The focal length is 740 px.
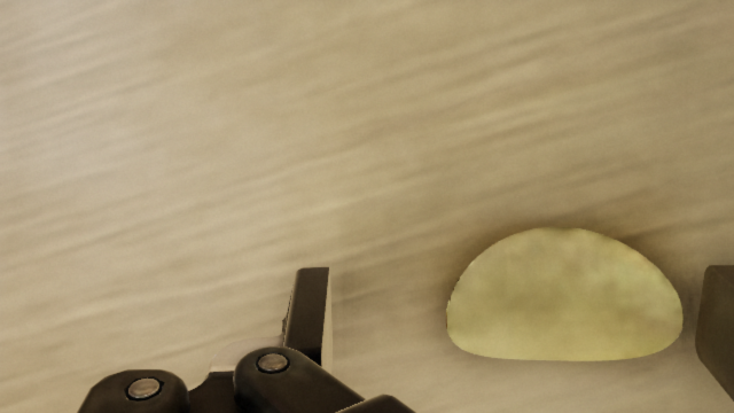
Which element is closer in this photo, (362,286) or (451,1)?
(451,1)

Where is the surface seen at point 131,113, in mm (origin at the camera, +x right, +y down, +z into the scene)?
(-52, -21, 165)

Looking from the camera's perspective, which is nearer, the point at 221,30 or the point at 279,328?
the point at 221,30

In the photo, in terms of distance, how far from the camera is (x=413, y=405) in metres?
0.19

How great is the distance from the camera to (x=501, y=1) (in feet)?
0.51

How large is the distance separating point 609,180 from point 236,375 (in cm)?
9.8

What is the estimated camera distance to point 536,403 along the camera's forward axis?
186mm

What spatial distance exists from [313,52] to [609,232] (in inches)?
3.10

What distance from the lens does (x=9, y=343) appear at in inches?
7.20

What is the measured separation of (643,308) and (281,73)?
0.312ft

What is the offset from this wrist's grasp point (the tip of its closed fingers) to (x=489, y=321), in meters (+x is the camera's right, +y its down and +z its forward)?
(-0.004, 0.008, 0.000)

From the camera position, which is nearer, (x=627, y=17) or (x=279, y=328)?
(x=627, y=17)

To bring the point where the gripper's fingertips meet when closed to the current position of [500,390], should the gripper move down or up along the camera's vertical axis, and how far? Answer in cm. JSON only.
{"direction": "down", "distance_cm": 2.8}

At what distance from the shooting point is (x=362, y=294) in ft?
0.58

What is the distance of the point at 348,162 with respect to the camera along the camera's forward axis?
0.17m

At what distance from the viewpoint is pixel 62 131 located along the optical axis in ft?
0.55

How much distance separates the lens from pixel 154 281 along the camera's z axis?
17.7 cm

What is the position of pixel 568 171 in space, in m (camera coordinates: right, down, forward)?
(0.045, -0.008, 0.167)

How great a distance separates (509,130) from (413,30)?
0.03 meters

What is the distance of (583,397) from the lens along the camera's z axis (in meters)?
0.18

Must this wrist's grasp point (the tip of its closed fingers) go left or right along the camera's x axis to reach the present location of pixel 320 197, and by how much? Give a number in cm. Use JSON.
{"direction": "left", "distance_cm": 4.3}

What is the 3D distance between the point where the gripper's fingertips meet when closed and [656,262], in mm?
36

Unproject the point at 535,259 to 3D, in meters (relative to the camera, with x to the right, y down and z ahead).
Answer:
(0.038, 0.012, 0.169)

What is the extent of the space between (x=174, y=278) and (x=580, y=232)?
0.312ft

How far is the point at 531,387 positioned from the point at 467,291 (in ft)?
0.12
